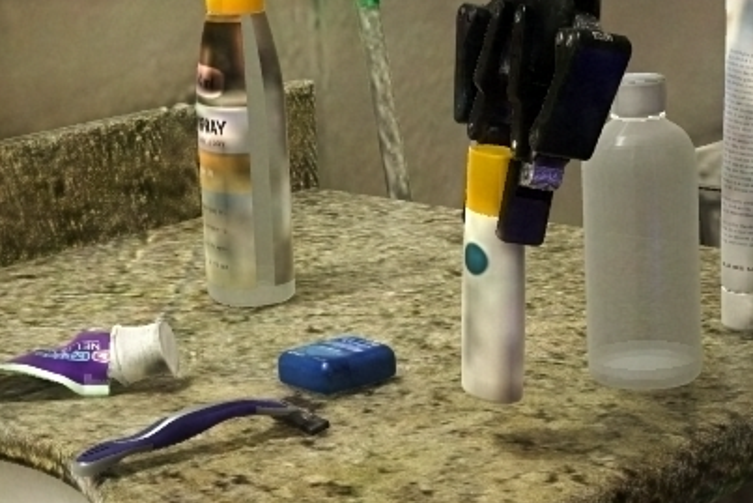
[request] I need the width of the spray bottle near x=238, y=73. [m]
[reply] 0.053 m
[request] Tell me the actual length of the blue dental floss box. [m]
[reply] 0.060 m
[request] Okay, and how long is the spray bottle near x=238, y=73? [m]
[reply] 0.173 m
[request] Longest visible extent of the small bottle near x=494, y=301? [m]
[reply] 0.086 m
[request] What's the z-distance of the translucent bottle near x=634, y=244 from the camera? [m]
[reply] 1.074 m
